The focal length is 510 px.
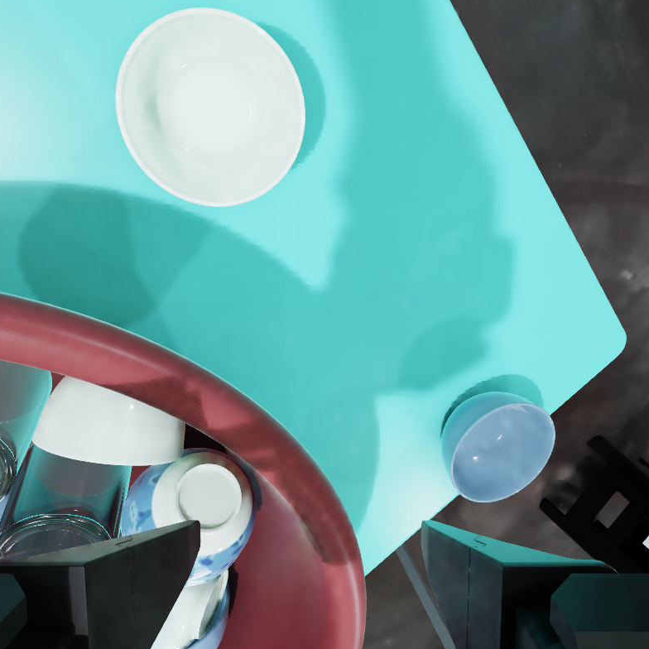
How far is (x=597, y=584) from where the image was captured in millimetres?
109

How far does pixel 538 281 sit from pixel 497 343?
60mm

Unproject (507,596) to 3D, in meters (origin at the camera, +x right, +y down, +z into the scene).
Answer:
(0.042, 0.063, 0.118)

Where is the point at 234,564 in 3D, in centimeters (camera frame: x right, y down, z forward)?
(-6.7, 17.9, 38.6)

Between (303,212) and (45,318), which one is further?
(303,212)

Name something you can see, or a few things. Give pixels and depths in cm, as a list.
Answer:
- white bowl (175, 103): 26.4 cm
- light blue bowl (513, 439): 45.0 cm

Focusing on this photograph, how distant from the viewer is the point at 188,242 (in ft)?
1.055

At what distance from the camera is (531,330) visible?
0.426 meters

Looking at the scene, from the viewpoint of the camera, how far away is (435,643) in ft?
5.697

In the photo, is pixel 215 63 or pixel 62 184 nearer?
pixel 215 63

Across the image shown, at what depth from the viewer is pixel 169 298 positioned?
1.090 feet

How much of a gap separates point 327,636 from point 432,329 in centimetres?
21.9

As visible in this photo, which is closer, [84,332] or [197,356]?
[84,332]

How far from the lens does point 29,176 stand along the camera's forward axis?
0.285m

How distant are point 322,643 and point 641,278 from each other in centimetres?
139.4

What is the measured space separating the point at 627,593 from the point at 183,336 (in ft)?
0.953

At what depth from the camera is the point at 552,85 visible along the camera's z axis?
106.8 cm

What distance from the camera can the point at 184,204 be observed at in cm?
31.2
